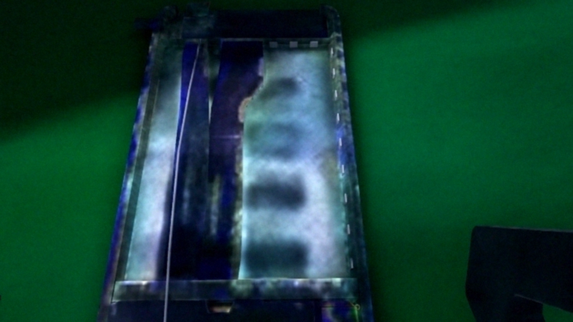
- Of the spot at (382, 241) and the spot at (473, 98), which is a longer way from the camera?
- The more distant is the spot at (473, 98).
- What depth would a depth sensor at the camera report for the spot at (180, 146)?
- Depth: 147 mm.
- Report the depth value at the spot at (305, 19).
- Estimated at 183 mm.
- How far from the camera would you say the spot at (245, 148) is?
- Roughly 151 mm from the viewpoint.
- distance from the spot at (382, 241) to the spot at (338, 128)?
- They're about 42 mm apart.
- Under 100 mm from the camera, the spot at (338, 128)?
- no
